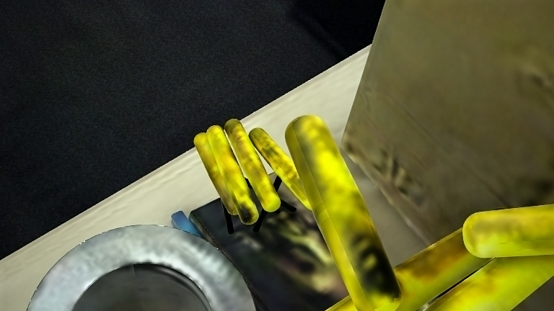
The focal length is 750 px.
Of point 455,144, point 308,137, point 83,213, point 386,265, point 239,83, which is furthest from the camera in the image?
point 239,83

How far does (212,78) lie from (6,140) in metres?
0.452

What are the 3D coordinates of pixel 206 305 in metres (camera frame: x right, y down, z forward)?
(-0.033, 0.070, 0.347)

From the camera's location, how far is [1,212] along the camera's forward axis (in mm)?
1448

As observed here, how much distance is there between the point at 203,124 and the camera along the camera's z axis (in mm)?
1590

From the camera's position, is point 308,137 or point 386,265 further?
point 308,137

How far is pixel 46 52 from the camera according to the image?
1.641 metres

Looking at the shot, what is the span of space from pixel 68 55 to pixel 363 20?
0.687m

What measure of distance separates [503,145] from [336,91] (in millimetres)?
211

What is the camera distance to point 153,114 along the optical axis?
5.218ft

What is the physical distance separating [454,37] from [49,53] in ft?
4.581

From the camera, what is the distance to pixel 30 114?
5.123 ft

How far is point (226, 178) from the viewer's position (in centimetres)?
41.1

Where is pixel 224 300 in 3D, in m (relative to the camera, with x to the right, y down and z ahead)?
(-0.024, 0.066, 0.338)

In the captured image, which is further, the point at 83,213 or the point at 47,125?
the point at 47,125

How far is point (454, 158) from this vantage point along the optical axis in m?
0.443

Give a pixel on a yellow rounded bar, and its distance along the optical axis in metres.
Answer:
(500, 235), 0.285 metres

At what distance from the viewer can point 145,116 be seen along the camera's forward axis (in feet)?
5.203
